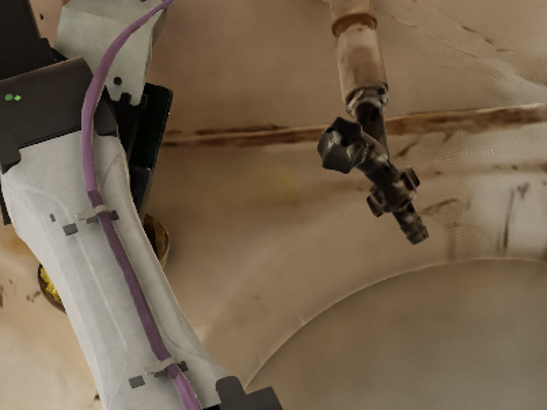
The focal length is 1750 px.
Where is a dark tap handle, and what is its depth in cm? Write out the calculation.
Pixel: (344, 141)
Endpoints: (336, 170), (349, 121)
Size in the image = √((349 − 336)² + (170 − 121)²) = 51 px
Physical size ≈ 3.0 cm
Distance = focal length × physical size / size in the image = 1750 × 3.0 / 51 = 102.9 cm
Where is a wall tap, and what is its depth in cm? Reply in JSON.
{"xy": [365, 98], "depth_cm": 105.5}
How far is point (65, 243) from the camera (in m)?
0.852
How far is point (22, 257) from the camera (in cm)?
125.1
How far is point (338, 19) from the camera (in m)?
1.091
